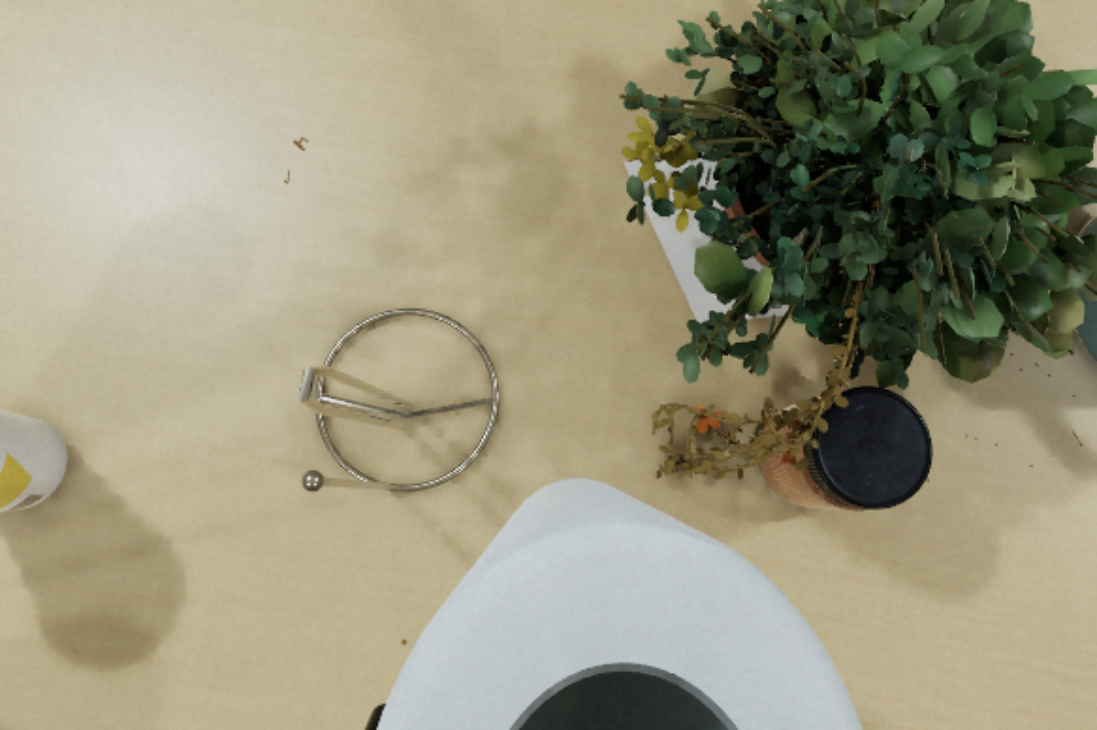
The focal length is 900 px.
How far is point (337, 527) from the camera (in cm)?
63.9
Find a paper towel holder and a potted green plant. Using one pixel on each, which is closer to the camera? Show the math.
Paper towel holder: at (309, 375), depth: about 38.4 cm
Potted green plant: at (906, 83), depth: about 50.7 cm
Comparison: 38.4 < 50.7
Closer: paper towel holder
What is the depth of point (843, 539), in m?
0.647
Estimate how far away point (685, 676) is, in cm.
10.5
